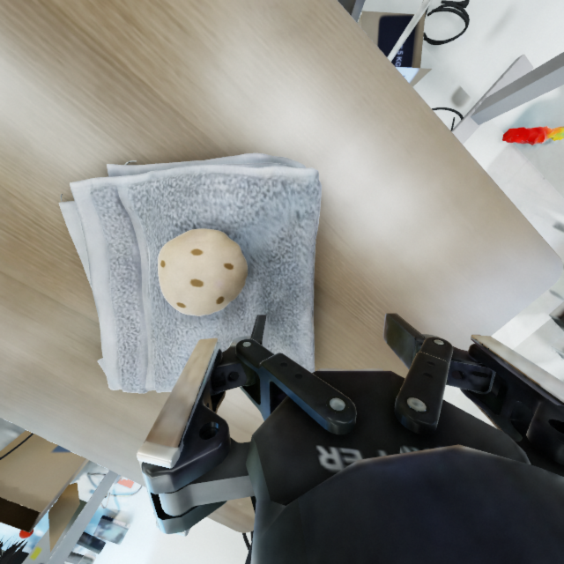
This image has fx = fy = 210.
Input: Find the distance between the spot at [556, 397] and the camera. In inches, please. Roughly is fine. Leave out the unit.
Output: 3
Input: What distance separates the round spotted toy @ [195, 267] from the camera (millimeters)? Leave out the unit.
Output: 111
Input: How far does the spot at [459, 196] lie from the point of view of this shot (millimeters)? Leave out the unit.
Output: 155
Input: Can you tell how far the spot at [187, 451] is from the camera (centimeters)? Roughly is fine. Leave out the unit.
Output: 6
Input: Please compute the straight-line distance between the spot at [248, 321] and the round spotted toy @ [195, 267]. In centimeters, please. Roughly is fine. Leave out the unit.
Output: 7
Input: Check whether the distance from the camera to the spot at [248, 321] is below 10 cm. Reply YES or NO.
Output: NO
